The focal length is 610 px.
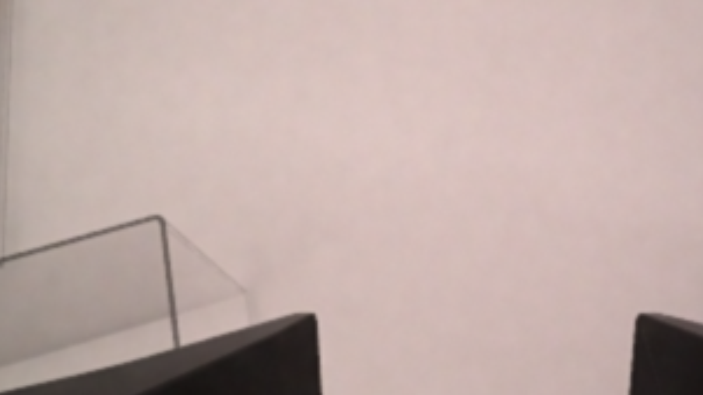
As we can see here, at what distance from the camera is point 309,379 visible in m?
0.074

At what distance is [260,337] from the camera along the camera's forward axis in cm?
5.8

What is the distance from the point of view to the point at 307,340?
0.073 m

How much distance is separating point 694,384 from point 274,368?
4.0cm

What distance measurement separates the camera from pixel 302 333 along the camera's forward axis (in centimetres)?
7.0

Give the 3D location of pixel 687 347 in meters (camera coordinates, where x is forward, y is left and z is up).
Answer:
(0.055, -0.032, -0.015)

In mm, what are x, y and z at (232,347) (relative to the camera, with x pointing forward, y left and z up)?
(53, 9, -12)

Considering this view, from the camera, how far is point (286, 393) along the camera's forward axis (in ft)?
0.209

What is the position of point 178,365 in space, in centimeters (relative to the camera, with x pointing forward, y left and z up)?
(4.6, 1.2, -1.2)

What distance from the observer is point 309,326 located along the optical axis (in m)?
0.074

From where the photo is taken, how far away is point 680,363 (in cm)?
5.7

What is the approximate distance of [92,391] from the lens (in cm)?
3.9

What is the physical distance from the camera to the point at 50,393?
39 millimetres
